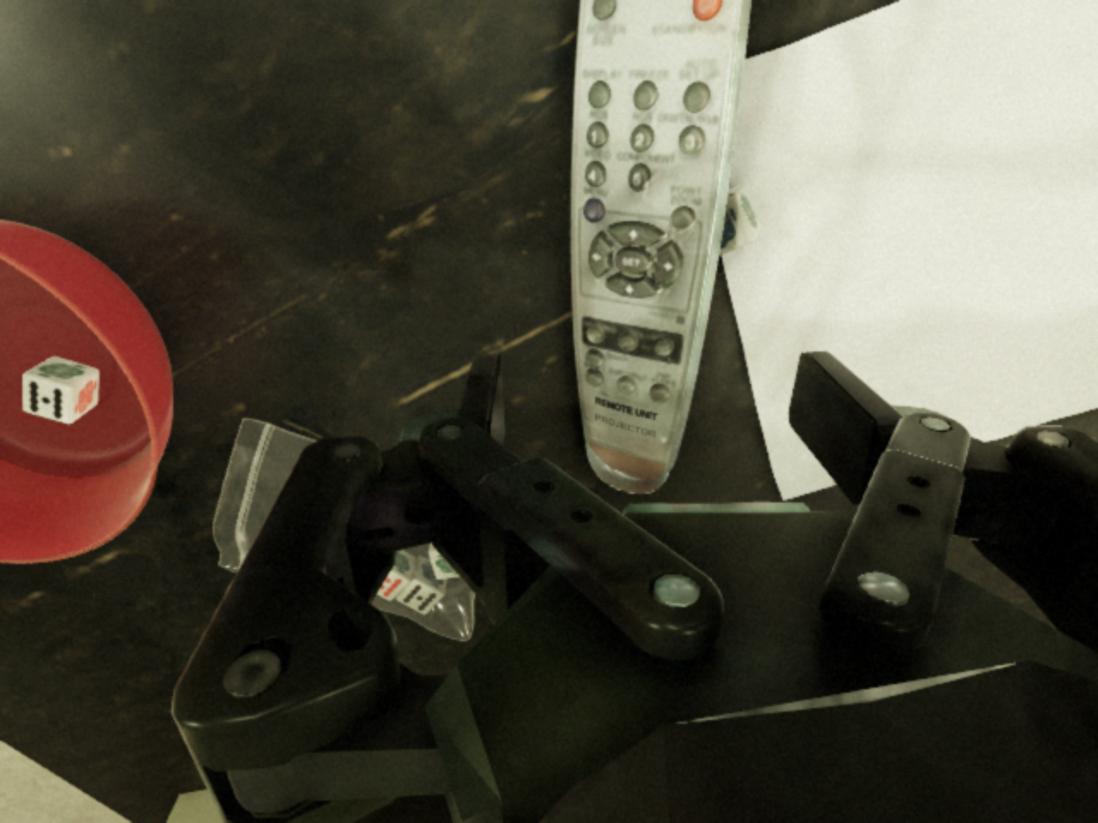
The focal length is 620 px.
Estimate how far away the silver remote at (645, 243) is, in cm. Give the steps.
True size ≈ 4.7 cm
Edge pixels: (569, 237), (720, 249)
Size in pixels = √((720 - 569)² + (249 - 237)²) = 151 px
Distance from the camera = focal length × true size / size in pixels = 620 × 4.7 / 151 = 19.3 cm
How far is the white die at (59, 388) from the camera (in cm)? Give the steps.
True size ≈ 2.1 cm
Edge pixels: (51, 418), (68, 360)
Size in pixels = √((68 - 51)² + (418 - 360)²) = 60 px
Distance from the camera = focal length × true size / size in pixels = 620 × 2.1 / 60 = 21.7 cm
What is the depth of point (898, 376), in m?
0.23
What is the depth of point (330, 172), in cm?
20.0
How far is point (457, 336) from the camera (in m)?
0.23
